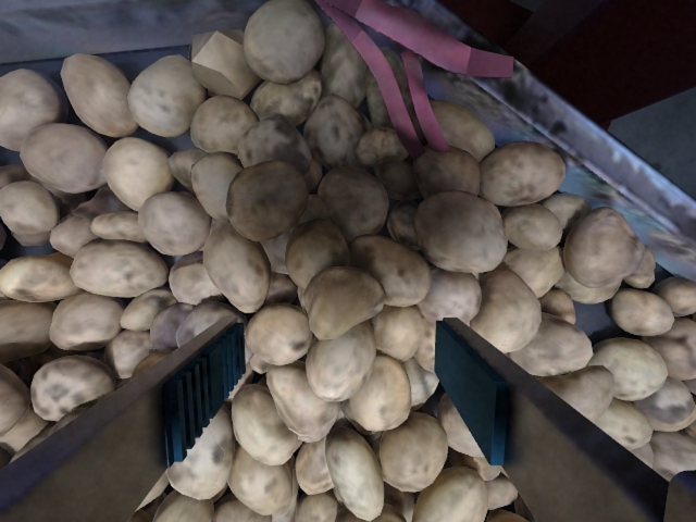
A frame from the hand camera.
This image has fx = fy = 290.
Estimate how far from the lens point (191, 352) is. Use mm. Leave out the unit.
82

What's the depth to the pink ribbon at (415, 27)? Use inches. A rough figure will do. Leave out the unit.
6

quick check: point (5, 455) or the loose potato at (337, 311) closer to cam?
loose potato at (337, 311)

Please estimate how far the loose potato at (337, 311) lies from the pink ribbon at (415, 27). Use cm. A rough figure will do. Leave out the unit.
15

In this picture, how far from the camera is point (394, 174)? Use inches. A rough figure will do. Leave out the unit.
8

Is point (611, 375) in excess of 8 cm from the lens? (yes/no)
Yes

